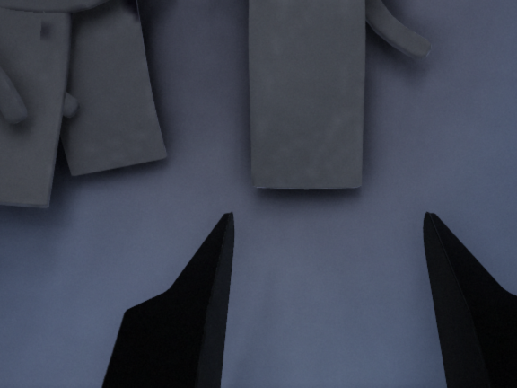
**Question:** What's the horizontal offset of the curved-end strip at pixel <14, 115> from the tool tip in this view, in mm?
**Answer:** left by 77

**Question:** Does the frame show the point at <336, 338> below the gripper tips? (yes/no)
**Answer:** Yes

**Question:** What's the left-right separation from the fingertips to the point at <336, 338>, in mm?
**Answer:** right by 4

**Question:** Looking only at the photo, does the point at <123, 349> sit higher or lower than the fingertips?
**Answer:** Lower

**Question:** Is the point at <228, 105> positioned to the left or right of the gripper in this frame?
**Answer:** left

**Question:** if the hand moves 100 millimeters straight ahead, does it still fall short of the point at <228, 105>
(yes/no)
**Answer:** No

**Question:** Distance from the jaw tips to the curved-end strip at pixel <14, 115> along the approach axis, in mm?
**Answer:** 43

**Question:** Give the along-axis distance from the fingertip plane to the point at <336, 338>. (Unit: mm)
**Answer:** 16

